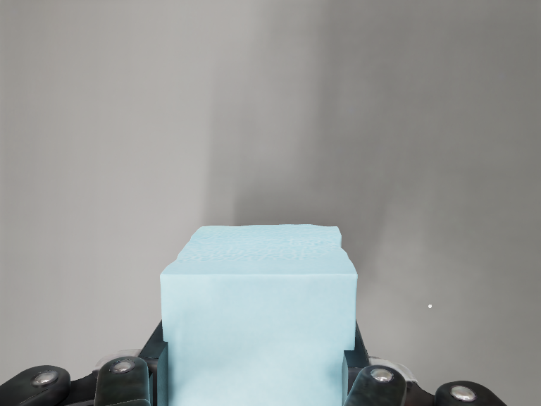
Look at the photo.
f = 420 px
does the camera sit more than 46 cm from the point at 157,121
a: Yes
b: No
b
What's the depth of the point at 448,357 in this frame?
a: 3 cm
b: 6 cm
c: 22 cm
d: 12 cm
c
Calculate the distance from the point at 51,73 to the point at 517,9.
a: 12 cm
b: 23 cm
b
